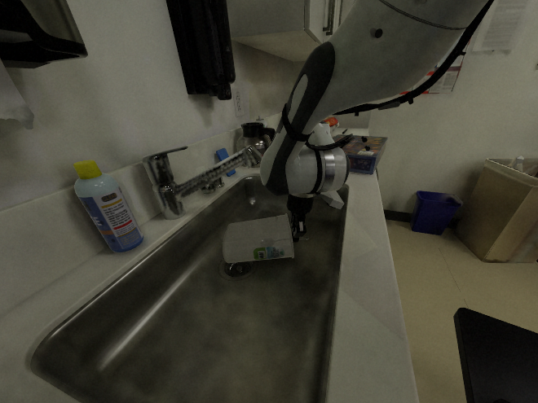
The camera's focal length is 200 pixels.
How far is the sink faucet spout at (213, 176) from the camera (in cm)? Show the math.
Physical span ≈ 26.1 cm
Edge pixels: (173, 198), (259, 151)
Span in the image = sqrt((259 - 173)^2 + (198 - 151)^2) = 98 px
Depth = focal length * physical span / span in the image = 200 * 26.1 / 98 = 53.3 cm
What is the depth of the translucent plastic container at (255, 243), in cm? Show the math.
Physical span ≈ 19.8 cm
Edge pixels: (223, 241), (291, 235)
Span in the image = sqrt((291 - 223)^2 + (241 - 235)^2) = 68 px
Depth = focal length * physical span / span in the image = 200 * 19.8 / 68 = 58.2 cm
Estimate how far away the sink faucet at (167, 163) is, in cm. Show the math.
Physical span ≈ 10.1 cm
Edge pixels: (164, 150), (173, 188)
Span in the image = sqrt((173 - 164)^2 + (188 - 150)^2) = 39 px
Depth = focal length * physical span / span in the image = 200 * 10.1 / 39 = 51.8 cm
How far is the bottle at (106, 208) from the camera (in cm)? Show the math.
Physical span ≈ 16.6 cm
Edge pixels: (91, 178), (128, 250)
Span in the image = sqrt((128 - 91)^2 + (250 - 178)^2) = 81 px
Depth = focal length * physical span / span in the image = 200 * 16.6 / 81 = 41.0 cm
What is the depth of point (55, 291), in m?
0.37
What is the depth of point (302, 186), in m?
0.38
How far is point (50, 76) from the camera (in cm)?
35.4
